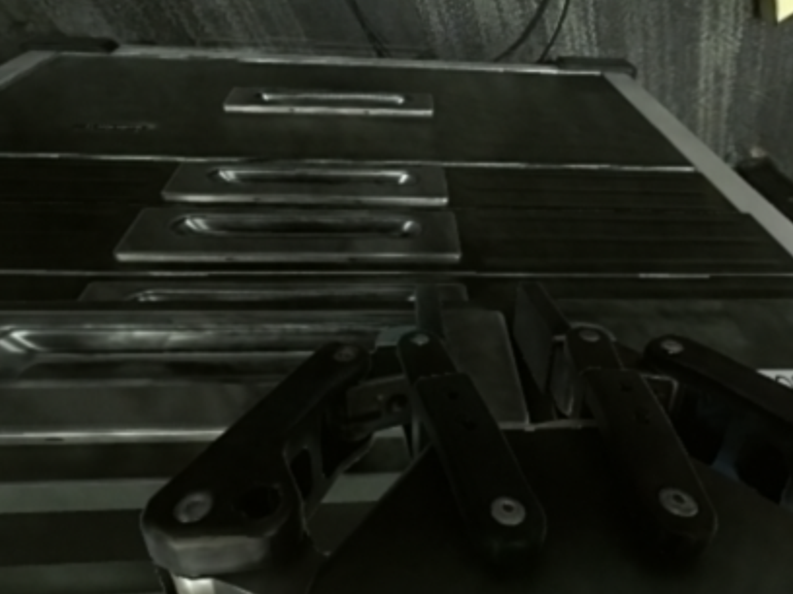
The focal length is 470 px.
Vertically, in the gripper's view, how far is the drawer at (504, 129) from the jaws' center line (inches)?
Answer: Up 1.3 in
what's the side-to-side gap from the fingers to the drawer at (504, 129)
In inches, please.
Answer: Right 3.1 in
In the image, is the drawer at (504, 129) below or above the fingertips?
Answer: Above
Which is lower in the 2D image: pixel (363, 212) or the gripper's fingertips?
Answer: The gripper's fingertips
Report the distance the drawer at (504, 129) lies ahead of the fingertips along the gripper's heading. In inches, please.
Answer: 12.8 in
